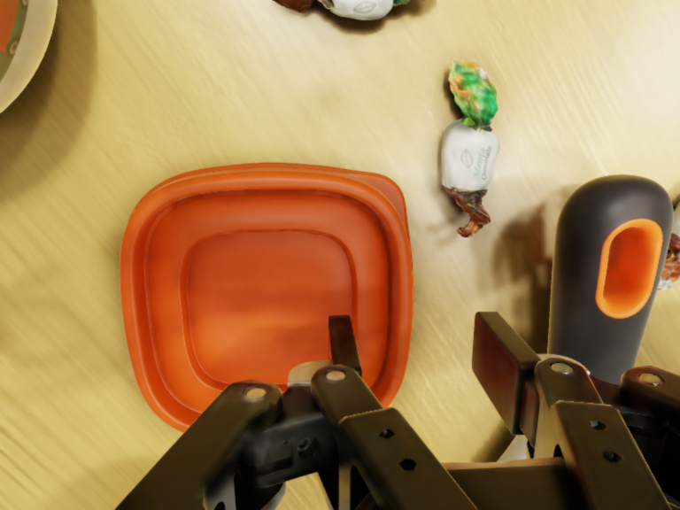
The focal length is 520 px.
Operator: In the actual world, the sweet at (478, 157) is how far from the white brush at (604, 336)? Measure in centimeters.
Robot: 7.8 cm
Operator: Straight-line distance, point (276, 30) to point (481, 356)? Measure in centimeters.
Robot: 13.1 cm
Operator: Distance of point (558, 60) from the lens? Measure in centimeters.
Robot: 19.4 cm
